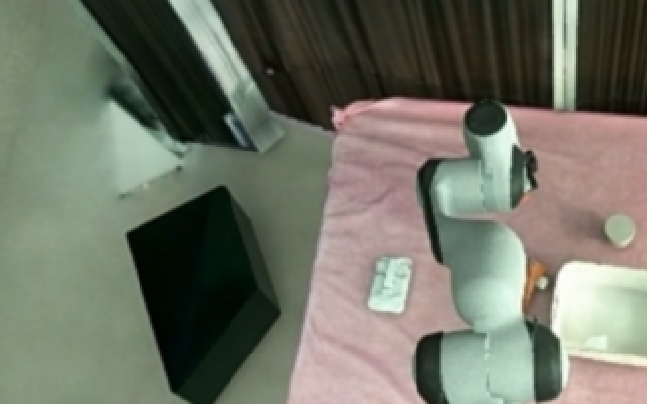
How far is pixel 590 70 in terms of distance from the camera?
224.3cm

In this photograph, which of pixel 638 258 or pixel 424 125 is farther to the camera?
pixel 424 125

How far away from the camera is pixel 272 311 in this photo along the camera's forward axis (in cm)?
302.8

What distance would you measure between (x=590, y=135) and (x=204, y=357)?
109.1 cm

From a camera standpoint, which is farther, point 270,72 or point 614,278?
point 270,72

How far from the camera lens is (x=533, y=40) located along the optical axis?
2126mm

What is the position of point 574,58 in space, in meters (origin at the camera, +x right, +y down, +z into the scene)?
(0.466, -0.266, 2.154)

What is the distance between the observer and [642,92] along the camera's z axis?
2.349 m

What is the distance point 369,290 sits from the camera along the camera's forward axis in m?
2.304

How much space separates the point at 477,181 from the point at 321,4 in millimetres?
660

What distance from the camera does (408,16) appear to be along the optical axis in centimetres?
225.8

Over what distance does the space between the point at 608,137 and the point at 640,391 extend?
20.08 inches

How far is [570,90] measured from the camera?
7.483 feet

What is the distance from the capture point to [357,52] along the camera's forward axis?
253.5cm

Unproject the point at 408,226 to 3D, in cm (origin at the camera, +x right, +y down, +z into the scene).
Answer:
(17.0, 4.9, 233.3)

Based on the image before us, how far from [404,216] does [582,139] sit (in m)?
0.388
